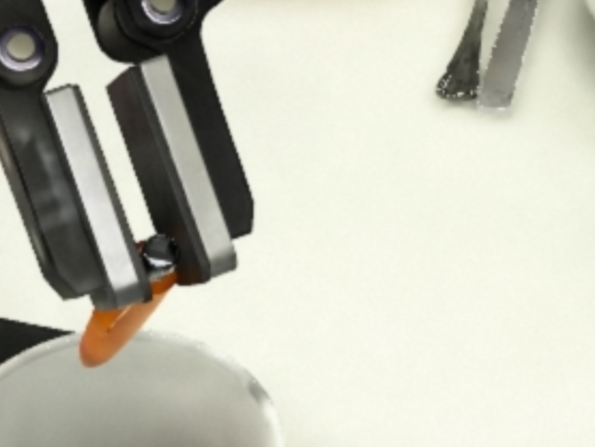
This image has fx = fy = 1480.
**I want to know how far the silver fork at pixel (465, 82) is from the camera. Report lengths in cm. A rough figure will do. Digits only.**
66

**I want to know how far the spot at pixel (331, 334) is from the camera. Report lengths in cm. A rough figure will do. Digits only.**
54

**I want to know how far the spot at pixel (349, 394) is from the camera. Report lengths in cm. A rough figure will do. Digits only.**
52

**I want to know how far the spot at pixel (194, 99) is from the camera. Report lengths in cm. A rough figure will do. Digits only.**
24

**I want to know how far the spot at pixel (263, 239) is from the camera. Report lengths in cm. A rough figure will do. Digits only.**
59

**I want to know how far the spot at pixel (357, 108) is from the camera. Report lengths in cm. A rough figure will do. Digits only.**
65

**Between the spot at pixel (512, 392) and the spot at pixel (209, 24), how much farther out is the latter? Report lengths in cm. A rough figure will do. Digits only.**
19

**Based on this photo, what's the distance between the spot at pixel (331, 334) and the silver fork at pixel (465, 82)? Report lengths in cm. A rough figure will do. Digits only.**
16

